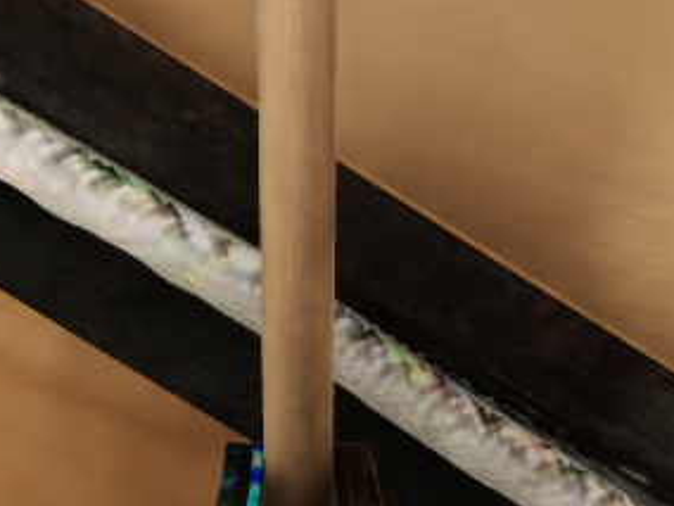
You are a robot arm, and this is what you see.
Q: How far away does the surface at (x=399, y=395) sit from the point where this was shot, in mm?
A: 205 millimetres
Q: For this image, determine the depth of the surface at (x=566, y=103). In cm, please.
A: 25.3 centimetres
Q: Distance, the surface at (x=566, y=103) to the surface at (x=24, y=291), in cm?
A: 14.4 centimetres
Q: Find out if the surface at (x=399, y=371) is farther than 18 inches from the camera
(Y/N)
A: N
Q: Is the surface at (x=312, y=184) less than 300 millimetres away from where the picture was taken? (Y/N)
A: Y
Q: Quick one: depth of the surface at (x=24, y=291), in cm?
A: 21.5 centimetres
